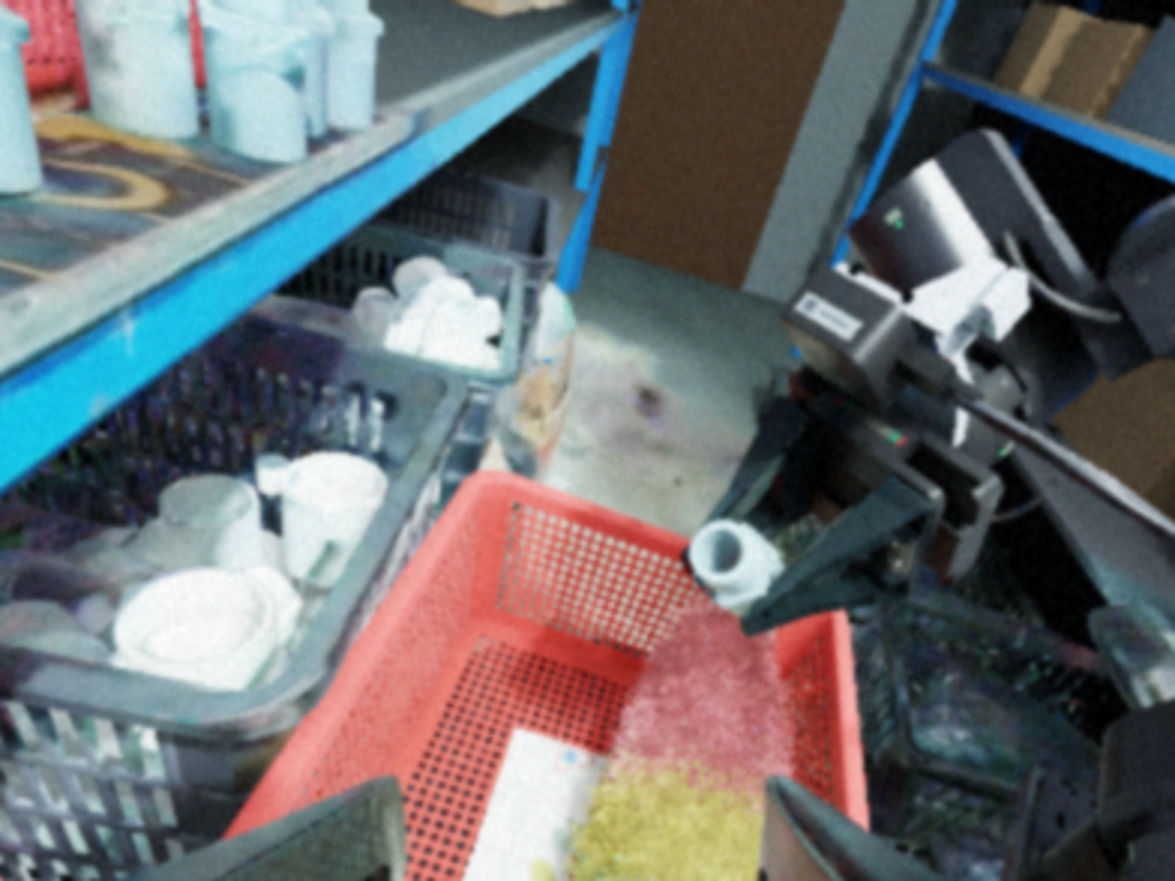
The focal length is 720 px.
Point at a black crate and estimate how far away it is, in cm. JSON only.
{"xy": [226, 750], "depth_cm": 31.5}
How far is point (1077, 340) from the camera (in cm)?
31.4
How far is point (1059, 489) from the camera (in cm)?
124.1
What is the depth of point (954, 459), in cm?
27.5
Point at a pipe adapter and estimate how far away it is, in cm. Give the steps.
Position in the image: (729, 582)
Edge pixels: (700, 530), (764, 594)
Size in pixels = sqrt((764 - 700)^2 + (594 - 530)^2) = 91 px
Real size ≈ 3.6 cm
Distance from the camera = focal length * real size / size in pixels = 720 * 3.6 / 91 = 28.5 cm
